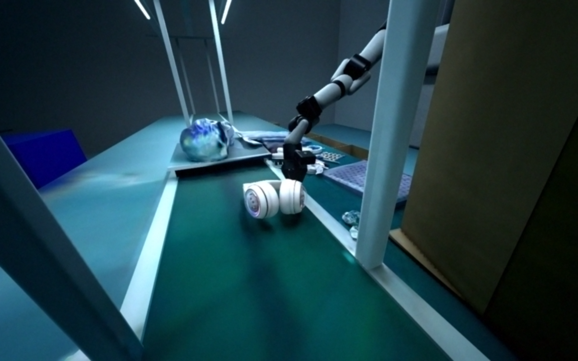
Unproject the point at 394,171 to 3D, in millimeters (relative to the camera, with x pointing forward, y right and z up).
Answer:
(283, 155, 13)

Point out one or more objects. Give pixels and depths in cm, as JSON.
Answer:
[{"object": "crumpled plastic bag", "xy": [200, 141], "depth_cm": 76.0}, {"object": "white post", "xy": [391, 114], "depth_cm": 25.1}]

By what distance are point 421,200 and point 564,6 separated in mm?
274

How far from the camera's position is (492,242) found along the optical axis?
246mm

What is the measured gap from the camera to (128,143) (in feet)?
4.838

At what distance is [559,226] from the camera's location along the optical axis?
0.186m

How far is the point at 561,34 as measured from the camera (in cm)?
16.7

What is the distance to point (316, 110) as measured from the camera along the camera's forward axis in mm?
558

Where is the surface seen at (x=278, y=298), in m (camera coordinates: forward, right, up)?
(0.326, -0.017, -0.201)

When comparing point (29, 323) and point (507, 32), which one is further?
point (29, 323)

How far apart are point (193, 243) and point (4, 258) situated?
322 mm

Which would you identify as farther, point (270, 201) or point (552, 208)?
point (270, 201)

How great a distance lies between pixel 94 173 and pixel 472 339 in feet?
4.483

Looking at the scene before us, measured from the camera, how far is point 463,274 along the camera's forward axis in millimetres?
294

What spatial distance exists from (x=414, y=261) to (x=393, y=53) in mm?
363

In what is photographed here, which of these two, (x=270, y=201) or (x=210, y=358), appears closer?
(x=210, y=358)

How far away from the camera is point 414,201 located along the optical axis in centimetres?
38.4

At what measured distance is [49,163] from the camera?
135.1cm
